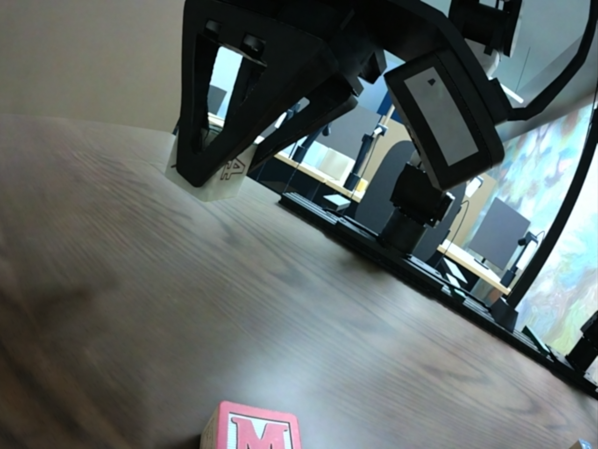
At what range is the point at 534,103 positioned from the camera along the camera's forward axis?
7.9 cm

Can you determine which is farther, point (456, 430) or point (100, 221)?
point (100, 221)

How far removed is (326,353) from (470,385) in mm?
163

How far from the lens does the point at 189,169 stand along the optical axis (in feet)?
0.364

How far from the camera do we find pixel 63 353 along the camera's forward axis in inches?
3.16

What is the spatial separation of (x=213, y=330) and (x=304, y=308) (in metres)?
0.087

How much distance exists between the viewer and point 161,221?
0.748 ft

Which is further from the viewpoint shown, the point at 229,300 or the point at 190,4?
the point at 229,300

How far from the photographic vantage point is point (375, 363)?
0.605 ft

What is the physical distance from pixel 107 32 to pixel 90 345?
0.499 m

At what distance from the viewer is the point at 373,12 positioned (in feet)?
0.253

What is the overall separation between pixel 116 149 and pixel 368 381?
1.359 feet

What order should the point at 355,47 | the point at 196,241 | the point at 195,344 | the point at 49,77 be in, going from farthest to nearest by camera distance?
the point at 49,77 → the point at 196,241 → the point at 195,344 → the point at 355,47

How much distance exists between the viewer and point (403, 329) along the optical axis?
0.254 metres

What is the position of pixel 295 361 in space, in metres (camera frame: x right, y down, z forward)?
(-0.002, 0.083, 0.155)

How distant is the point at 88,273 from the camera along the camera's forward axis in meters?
0.129

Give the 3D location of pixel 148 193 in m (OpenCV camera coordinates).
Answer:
(-0.161, -0.033, 0.263)

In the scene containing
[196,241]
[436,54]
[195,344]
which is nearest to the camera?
[436,54]

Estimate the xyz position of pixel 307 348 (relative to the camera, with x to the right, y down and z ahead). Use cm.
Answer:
(0.5, 8.2, 17.0)

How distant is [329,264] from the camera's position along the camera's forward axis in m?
0.323

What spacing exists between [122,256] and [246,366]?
11.0cm

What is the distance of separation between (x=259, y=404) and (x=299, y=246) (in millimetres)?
229

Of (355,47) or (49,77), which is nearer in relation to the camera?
(355,47)
